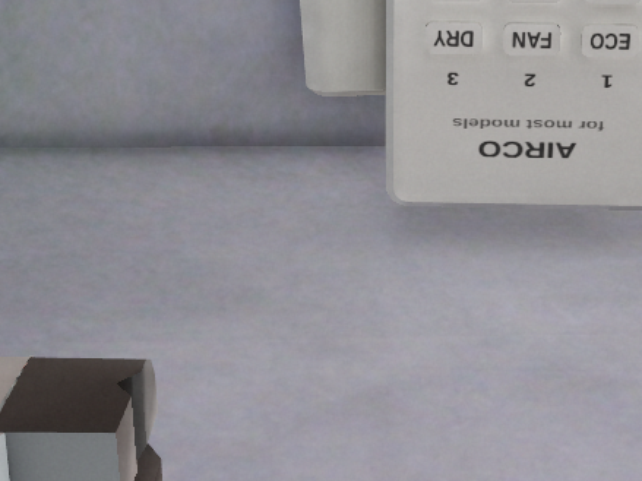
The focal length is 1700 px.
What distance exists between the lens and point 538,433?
217 mm

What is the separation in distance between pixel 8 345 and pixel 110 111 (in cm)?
7.7

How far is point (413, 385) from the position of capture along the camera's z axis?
23.0 cm

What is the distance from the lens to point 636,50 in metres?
0.249

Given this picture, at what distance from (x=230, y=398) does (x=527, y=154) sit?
6.2 cm

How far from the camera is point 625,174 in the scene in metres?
0.258

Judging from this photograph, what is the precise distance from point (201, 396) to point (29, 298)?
4.2 cm

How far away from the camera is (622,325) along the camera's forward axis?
24.3 centimetres

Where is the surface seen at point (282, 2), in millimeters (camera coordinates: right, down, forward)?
(-7, -42, 302)

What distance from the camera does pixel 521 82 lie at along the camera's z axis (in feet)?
0.831

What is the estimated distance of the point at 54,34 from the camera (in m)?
0.308

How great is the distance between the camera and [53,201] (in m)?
0.294

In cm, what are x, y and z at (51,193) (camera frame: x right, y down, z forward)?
(-4.6, -0.8, 29.7)

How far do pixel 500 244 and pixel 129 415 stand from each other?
0.146 m

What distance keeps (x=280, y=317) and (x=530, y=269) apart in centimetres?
4.0

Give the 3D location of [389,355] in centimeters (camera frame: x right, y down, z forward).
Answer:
(1.0, 1.6, 23.8)

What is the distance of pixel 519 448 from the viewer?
0.214 meters
